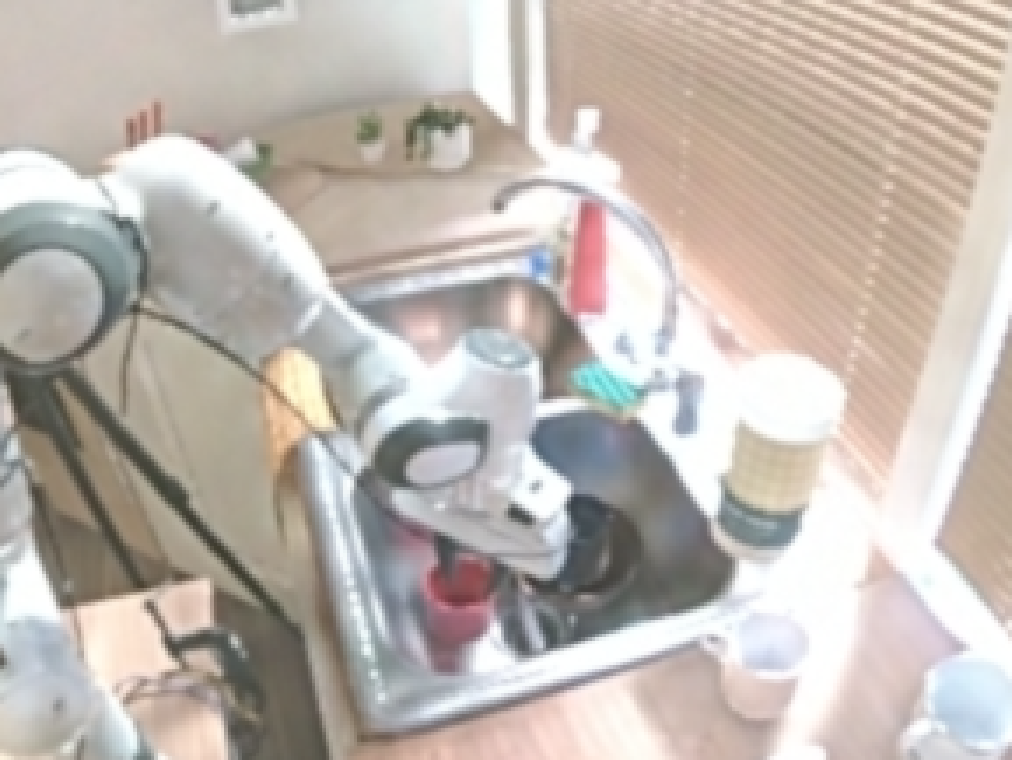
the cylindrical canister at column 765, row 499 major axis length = 22.3 cm
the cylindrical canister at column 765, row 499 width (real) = 10.3 cm
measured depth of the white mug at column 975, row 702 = 76.5 cm
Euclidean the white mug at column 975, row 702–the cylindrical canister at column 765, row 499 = 30.1 cm
